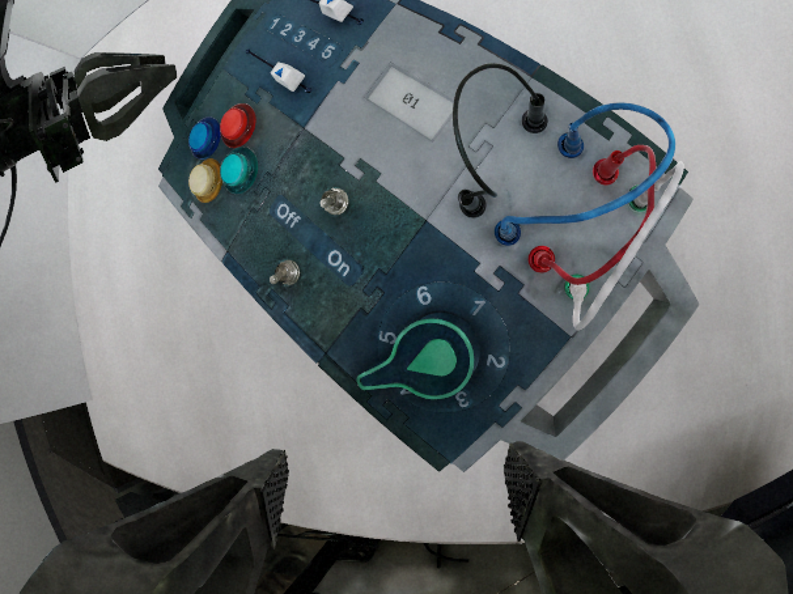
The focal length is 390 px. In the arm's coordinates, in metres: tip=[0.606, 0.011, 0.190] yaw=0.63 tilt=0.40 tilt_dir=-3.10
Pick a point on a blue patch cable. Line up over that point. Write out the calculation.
Blue patch cable: pixel (565, 219)
Going straight down, the gripper lands at: (454, 371)
Gap right in the picture ~ 0.046 m
Gap up in the picture ~ 0.069 m
Picture right, in the arm's axes = (cos(yaw), sin(yaw)) = (cos(0.63), sin(0.63)) = (0.808, 0.589)
Picture up, in the arm's axes = (-sin(yaw), cos(yaw)) = (-0.589, 0.808)
Move = gap right * picture right + gap up * picture up = 0.046 * (0.808, 0.589) + 0.069 * (-0.589, 0.808) = (-0.003, 0.083) m
Target = tip + move = (0.606, 0.011) + (-0.003, 0.083) = (0.603, 0.094) m
Length of the move = sqrt((-0.003)**2 + 0.083**2) = 0.083 m
Lined up before moving (within 0.02 m)? 0.083 >= 0.02, so no
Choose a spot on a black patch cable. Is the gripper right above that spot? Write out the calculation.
Black patch cable: pixel (470, 195)
Going straight down, the gripper lands at: (454, 371)
Gap right in the picture ~ 0.009 m
Gap up in the picture ~ 0.084 m
Picture right, in the arm's axes = (cos(yaw), sin(yaw)) = (cos(0.63), sin(0.63)) = (0.808, 0.589)
Picture up, in the arm's axes = (-sin(yaw), cos(yaw)) = (-0.589, 0.808)
Move = gap right * picture right + gap up * picture up = 0.009 * (0.808, 0.589) + 0.084 * (-0.589, 0.808) = (-0.042, 0.073) m
Target = tip + move = (0.606, 0.011) + (-0.042, 0.073) = (0.564, 0.084) m
Length of the move = sqrt((-0.042)**2 + 0.073**2) = 0.084 m
Lined up (within 0.02 m)? 0.084 >= 0.02, so no
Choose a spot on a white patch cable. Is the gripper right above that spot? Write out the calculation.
White patch cable: pixel (636, 242)
Going straight down, the gripper lands at: (454, 371)
Gap right in the picture ~ 0.067 m
Gap up in the picture ~ 0.061 m
Picture right, in the arm's axes = (cos(yaw), sin(yaw)) = (cos(0.63), sin(0.63)) = (0.808, 0.589)
Picture up, in the arm's axes = (-sin(yaw), cos(yaw)) = (-0.589, 0.808)
Move = gap right * picture right + gap up * picture up = 0.067 * (0.808, 0.589) + 0.061 * (-0.589, 0.808) = (0.018, 0.089) m
Target = tip + move = (0.606, 0.011) + (0.018, 0.089) = (0.624, 0.100) m
Length of the move = sqrt(0.018**2 + 0.089**2) = 0.091 m
Lined up (within 0.02 m)? 0.091 >= 0.02, so no
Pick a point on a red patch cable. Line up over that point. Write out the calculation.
Red patch cable: pixel (590, 276)
Going straight down, the gripper lands at: (454, 371)
Gap right in the picture ~ 0.056 m
Gap up in the picture ~ 0.050 m
Picture right, in the arm's axes = (cos(yaw), sin(yaw)) = (cos(0.63), sin(0.63)) = (0.808, 0.589)
Picture up, in the arm's axes = (-sin(yaw), cos(yaw)) = (-0.589, 0.808)
Move = gap right * picture right + gap up * picture up = 0.056 * (0.808, 0.589) + 0.050 * (-0.589, 0.808) = (0.016, 0.073) m
Target = tip + move = (0.606, 0.011) + (0.016, 0.073) = (0.622, 0.084) m
Length of the move = sqrt(0.016**2 + 0.073**2) = 0.075 m
Lined up before moving (within 0.02 m)? 0.075 >= 0.02, so no
